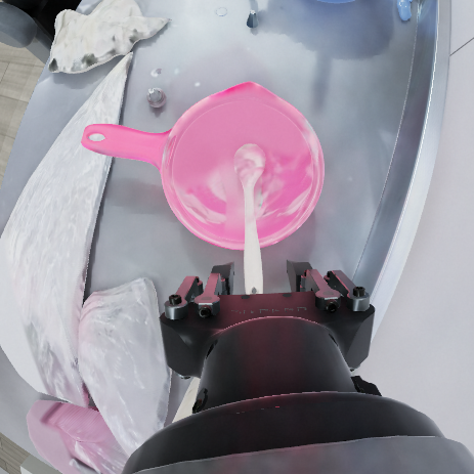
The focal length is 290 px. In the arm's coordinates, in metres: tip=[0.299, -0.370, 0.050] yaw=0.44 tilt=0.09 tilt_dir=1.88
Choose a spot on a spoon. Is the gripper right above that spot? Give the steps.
Spoon: at (244, 165)
Spot straight below the gripper: (257, 254)
Offset right in the picture ≈ -0.009 m
Offset up in the picture ≈ 0.097 m
Picture right, in the arm's axes = (cos(yaw), sin(yaw)) = (cos(0.44), sin(0.44)) = (0.905, 0.426)
Picture up, in the arm's axes = (-sin(yaw), cos(yaw)) = (-0.426, 0.905)
Move = offset right × picture right + offset up × picture up = -0.009 × (0.905, 0.426) + 0.097 × (-0.426, 0.905) = (-0.049, 0.084) m
New position = tip + move = (0.299, -0.370) + (-0.049, 0.084) = (0.250, -0.286) m
Length of the move = √((-0.049)² + 0.084²) = 0.097 m
Lined up (within 0.02 m)? 0.097 ≥ 0.02, so no
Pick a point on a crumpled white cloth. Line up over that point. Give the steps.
Crumpled white cloth: at (112, 31)
Spot straight below the gripper: (257, 254)
Offset right in the picture ≈ -0.192 m
Offset up in the picture ≈ 0.314 m
Picture right, in the arm's axes = (cos(yaw), sin(yaw)) = (cos(0.44), sin(0.44)) = (0.905, 0.426)
Picture up, in the arm's axes = (-sin(yaw), cos(yaw)) = (-0.426, 0.905)
Move = offset right × picture right + offset up × picture up = -0.192 × (0.905, 0.426) + 0.314 × (-0.426, 0.905) = (-0.308, 0.202) m
New position = tip + move = (0.299, -0.370) + (-0.308, 0.202) = (-0.009, -0.168) m
Length of the move = √((-0.308)² + 0.202²) = 0.368 m
Already lined up (within 0.02 m)? 0.368 ≥ 0.02, so no
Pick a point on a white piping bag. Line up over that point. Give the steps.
White piping bag: at (38, 240)
Spot straight below the gripper: (257, 254)
Offset right in the picture ≈ -0.308 m
Offset up in the picture ≈ 0.012 m
Picture right, in the arm's axes = (cos(yaw), sin(yaw)) = (cos(0.44), sin(0.44)) = (0.905, 0.426)
Picture up, in the arm's axes = (-sin(yaw), cos(yaw)) = (-0.426, 0.905)
Move = offset right × picture right + offset up × picture up = -0.308 × (0.905, 0.426) + 0.012 × (-0.426, 0.905) = (-0.284, -0.120) m
New position = tip + move = (0.299, -0.370) + (-0.284, -0.120) = (0.015, -0.490) m
Length of the move = √((-0.284)² + (-0.120)²) = 0.308 m
Already lined up (within 0.02 m)? 0.308 ≥ 0.02, so no
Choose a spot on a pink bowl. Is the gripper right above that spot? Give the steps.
Pink bowl: at (205, 137)
Spot straight below the gripper: (257, 254)
Offset right in the picture ≈ -0.055 m
Offset up in the picture ≈ 0.134 m
Picture right, in the arm's axes = (cos(yaw), sin(yaw)) = (cos(0.44), sin(0.44)) = (0.905, 0.426)
Picture up, in the arm's axes = (-sin(yaw), cos(yaw)) = (-0.426, 0.905)
Move = offset right × picture right + offset up × picture up = -0.055 × (0.905, 0.426) + 0.134 × (-0.426, 0.905) = (-0.107, 0.098) m
New position = tip + move = (0.299, -0.370) + (-0.107, 0.098) = (0.192, -0.272) m
Length of the move = √((-0.107)² + 0.098²) = 0.145 m
Lined up (within 0.02 m)? 0.145 ≥ 0.02, so no
